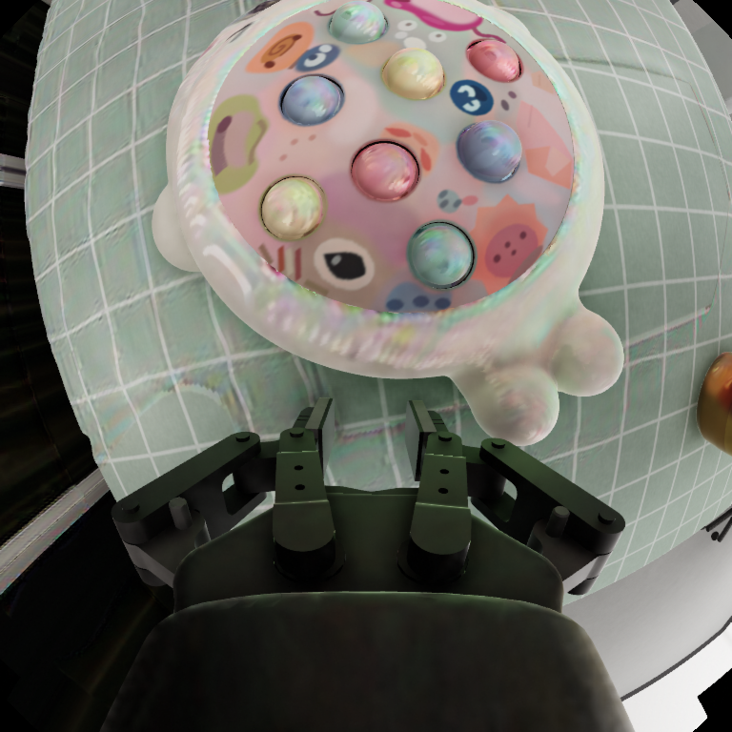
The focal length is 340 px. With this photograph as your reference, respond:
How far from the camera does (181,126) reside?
101 mm

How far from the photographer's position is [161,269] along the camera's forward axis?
0.511 feet

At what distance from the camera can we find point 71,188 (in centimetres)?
14.0

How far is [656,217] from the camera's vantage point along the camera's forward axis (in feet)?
0.466

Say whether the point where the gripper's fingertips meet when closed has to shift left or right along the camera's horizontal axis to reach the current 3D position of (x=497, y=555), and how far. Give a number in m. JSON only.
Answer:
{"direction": "right", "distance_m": 0.026}

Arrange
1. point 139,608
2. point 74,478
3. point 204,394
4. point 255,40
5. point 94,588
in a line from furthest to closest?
1. point 74,478
2. point 139,608
3. point 94,588
4. point 204,394
5. point 255,40

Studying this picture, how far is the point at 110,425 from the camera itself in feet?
0.590

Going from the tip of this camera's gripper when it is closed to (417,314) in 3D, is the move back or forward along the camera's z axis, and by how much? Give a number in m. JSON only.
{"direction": "back", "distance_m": 0.042}

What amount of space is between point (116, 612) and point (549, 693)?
489mm

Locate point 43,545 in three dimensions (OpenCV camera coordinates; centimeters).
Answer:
(-37.0, 20.6, 22.0)

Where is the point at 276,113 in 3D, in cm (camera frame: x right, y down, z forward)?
(-3.2, -9.0, 9.5)

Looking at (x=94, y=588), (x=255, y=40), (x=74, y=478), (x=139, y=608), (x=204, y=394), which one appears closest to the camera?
(x=255, y=40)

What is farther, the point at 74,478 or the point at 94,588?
the point at 74,478

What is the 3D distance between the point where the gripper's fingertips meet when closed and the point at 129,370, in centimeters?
14.8

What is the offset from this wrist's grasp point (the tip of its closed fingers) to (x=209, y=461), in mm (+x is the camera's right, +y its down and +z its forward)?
(-50, 3, -62)

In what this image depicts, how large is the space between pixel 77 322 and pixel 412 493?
223mm

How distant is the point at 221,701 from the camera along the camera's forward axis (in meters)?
0.015

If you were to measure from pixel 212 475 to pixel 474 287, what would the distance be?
0.337ft

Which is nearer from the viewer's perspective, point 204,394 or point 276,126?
point 276,126

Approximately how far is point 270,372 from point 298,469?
0.092 metres

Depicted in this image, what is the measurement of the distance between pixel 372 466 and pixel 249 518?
3.52 inches

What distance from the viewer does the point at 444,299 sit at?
111 millimetres

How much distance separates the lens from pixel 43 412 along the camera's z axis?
0.939 ft

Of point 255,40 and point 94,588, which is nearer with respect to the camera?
point 255,40

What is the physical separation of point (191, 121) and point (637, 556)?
1.448ft

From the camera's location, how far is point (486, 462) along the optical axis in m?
0.105

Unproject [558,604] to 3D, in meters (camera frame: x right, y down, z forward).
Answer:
(0.037, 0.046, 0.046)
